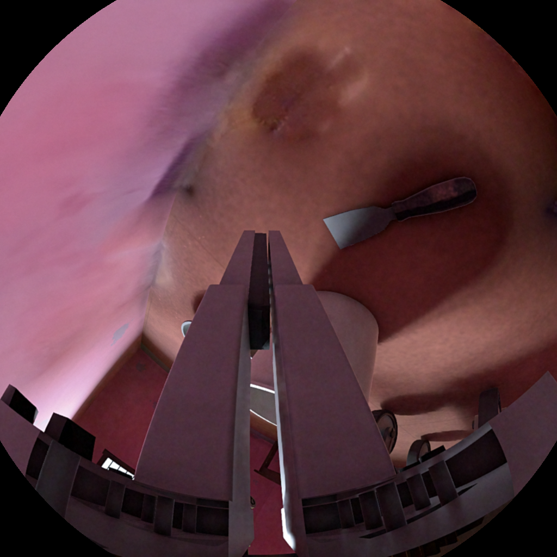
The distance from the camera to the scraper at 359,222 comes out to 25.6cm.
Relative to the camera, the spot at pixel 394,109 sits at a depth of 15.9cm.
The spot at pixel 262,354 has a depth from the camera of 28.6cm.
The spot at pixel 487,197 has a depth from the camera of 15.9cm.
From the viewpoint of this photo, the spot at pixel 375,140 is 19.1cm away.
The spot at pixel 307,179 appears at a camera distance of 25.7cm.
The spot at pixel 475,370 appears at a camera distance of 29.8cm.
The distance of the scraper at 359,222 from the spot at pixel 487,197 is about 16.7cm.
